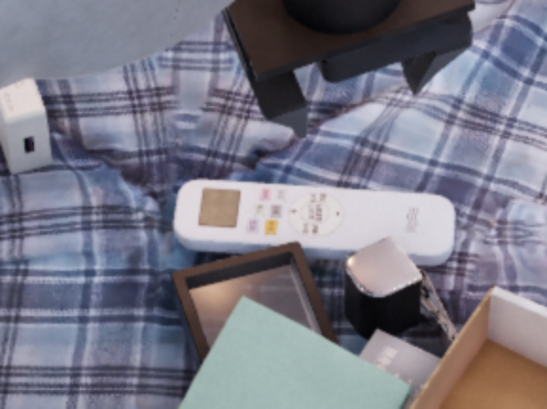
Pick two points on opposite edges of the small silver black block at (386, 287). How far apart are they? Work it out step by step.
Physical size ~ 4.0 cm
Endpoints: (344, 287), (422, 287)
Size in the image = 422 - 344 = 78 px
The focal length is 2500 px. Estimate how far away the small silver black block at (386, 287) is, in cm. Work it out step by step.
Distance from the camera = focal length * physical size / size in the image = 2500 * 4.0 / 78 = 128.2 cm
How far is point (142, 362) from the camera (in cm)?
128.6
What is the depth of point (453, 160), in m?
1.38
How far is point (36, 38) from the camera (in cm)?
90.3
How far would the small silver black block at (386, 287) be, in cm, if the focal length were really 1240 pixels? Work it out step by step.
Distance from the camera = focal length * physical size / size in the image = 1240 * 4.0 / 78 = 63.6 cm
